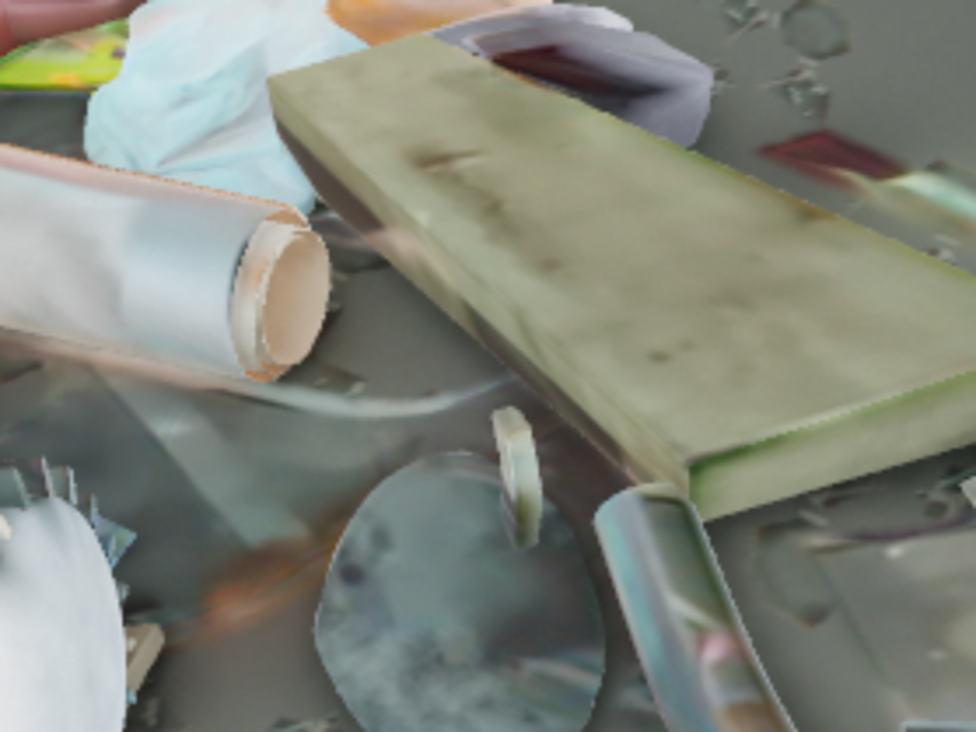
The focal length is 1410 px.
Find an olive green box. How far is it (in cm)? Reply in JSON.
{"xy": [571, 257], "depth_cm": 58.6}
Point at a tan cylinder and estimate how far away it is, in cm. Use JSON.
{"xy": [26, 271], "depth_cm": 62.5}
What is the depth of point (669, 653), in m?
0.496
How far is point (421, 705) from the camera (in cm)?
52.2
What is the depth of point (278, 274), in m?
0.662
